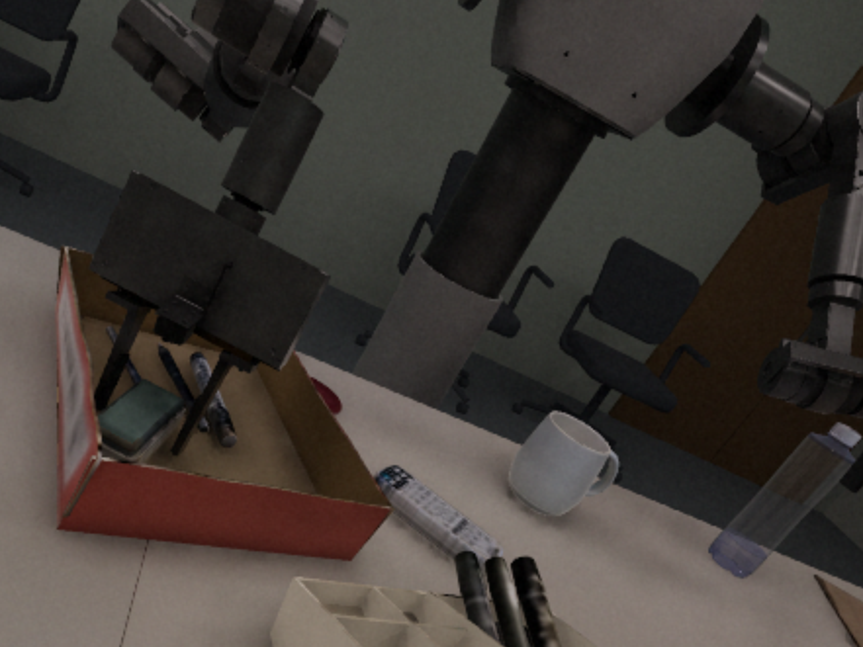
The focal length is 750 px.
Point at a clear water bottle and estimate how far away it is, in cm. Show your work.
Location: (813, 475)
Opposite edges: (724, 568), (839, 440)
Size in pixels = sqrt((839 - 724)^2 + (568 - 440)^2) = 172 px
Actual size: about 21.7 cm
Depth = focal length * actual size / size in pixels = 750 * 21.7 / 172 = 94.6 cm
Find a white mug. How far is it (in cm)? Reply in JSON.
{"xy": [560, 477], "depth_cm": 84.6}
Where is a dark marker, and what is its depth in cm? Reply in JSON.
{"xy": [474, 587], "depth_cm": 53.1}
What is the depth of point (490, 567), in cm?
55.9
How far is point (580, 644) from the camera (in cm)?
54.5
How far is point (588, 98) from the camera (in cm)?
99.7
